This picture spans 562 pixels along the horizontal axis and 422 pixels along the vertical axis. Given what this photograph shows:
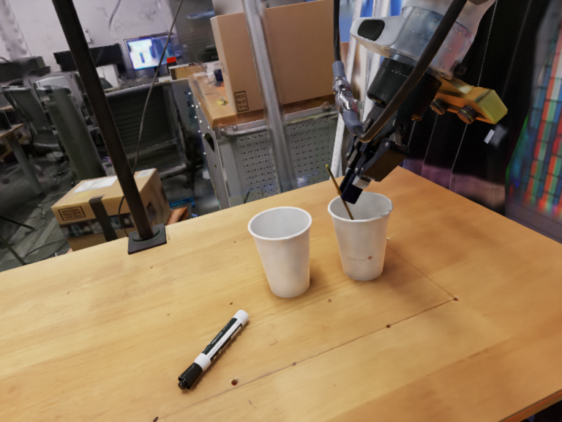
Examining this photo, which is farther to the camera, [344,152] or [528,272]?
[344,152]

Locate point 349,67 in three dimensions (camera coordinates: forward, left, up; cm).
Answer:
(134.1, -25.1, 52.5)

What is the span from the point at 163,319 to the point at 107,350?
7.9 centimetres

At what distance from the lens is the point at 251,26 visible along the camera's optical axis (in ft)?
3.78

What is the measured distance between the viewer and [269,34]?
3.918 ft

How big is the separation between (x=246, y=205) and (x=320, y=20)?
0.79m

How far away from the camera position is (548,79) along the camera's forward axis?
2.410 ft

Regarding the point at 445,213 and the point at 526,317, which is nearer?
the point at 526,317

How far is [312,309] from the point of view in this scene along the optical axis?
500 mm

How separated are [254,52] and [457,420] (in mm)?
1117

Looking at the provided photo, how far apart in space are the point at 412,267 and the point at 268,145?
3.083 ft

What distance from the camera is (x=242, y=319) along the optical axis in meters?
0.48

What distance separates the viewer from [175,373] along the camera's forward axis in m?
0.44

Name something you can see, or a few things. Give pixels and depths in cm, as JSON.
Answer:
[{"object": "white cup", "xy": [282, 250], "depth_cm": 47.8}]

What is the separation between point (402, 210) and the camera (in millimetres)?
700

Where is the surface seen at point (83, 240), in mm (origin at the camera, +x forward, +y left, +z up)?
(1385, 751, -112)

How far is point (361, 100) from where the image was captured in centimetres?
155.6

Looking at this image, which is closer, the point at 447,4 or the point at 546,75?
the point at 447,4
